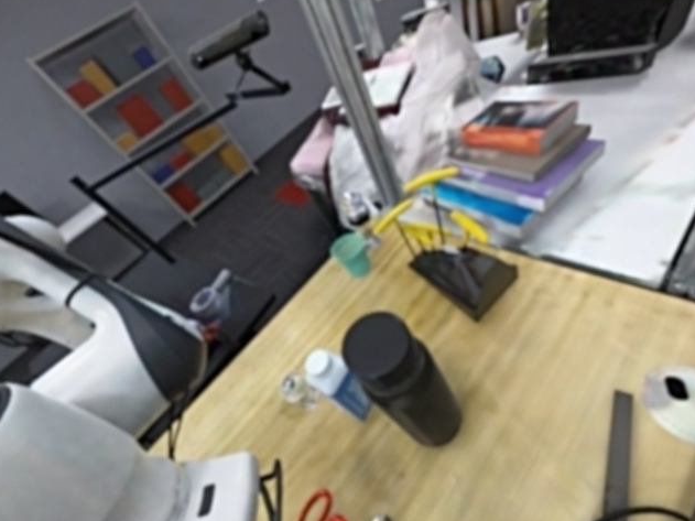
I need to know: is the black hex key stand at column 471, row 290 nearer the camera than the spot at pixel column 60, row 324 is? (yes/no)
Answer: yes
Estimate the camera's range to the book at column 510, row 132. I need it in cm.
Answer: 63 centimetres
Check whether the black water bottle at column 440, row 412 lies at a greater depth than the spot at pixel column 474, row 296. (yes/no)
Answer: no
What's the extra depth of the spot at pixel column 354, row 187 beyond the spot at pixel column 557, row 507 (cm)?
Answer: 62 centimetres
The spot at pixel column 248, row 19 is how far from the camera (cm)?
Answer: 56 centimetres
From the camera's point of view, which is nearer: the spot at pixel column 11, row 286 or the spot at pixel column 24, row 245?
Answer: the spot at pixel column 24, row 245
If you measured straight from the black water bottle at column 440, row 412 to the spot at pixel column 557, row 507 with a ruler, what would you get (cm)?
Answer: 16 centimetres
how far is it the book at column 510, row 132 to the black hex key stand at column 471, row 290
I need it in cm.
Answer: 37 centimetres
